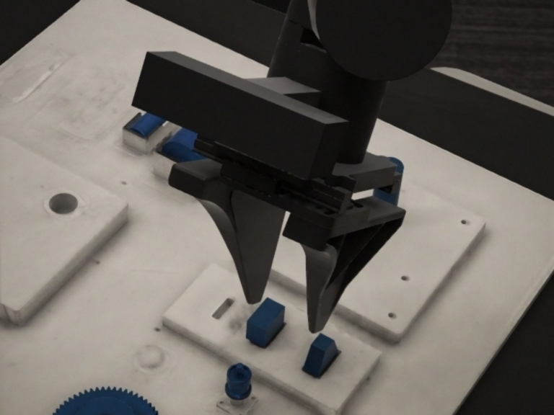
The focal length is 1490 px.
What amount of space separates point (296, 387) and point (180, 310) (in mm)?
84

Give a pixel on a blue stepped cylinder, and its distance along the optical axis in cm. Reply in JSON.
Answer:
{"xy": [239, 385], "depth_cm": 79.3}

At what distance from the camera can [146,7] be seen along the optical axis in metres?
1.06

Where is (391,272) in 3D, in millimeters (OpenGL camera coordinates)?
(67, -38, -876)

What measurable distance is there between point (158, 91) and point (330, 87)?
8.8 cm

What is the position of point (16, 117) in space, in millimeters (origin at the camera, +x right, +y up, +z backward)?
(-168, 58, -961)

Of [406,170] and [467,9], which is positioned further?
[467,9]

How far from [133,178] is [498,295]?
0.776ft

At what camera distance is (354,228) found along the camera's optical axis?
27.56 inches

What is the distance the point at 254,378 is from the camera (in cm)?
82.8

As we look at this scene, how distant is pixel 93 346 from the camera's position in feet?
2.75

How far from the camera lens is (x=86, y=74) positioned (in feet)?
3.26

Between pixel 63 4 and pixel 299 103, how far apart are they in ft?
1.49

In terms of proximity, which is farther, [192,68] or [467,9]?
[467,9]

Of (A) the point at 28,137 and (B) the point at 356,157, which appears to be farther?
(A) the point at 28,137

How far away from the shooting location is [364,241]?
29.34 inches

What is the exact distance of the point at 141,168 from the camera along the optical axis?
936 millimetres

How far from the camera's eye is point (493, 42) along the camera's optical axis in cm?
222.1

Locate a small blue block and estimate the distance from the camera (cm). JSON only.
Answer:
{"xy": [314, 363], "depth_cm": 81.7}
